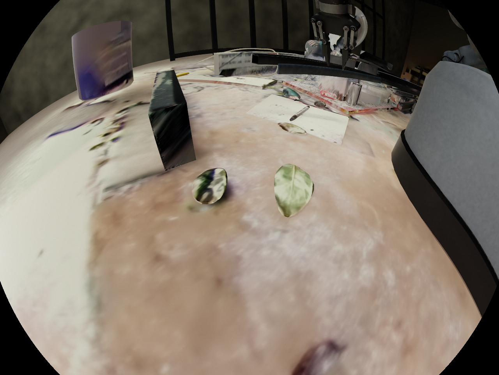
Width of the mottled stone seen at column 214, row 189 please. Best guess: 4.9 centimeters.
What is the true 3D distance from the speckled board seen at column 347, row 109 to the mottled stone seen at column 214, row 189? The distance is about 50.3 centimeters.
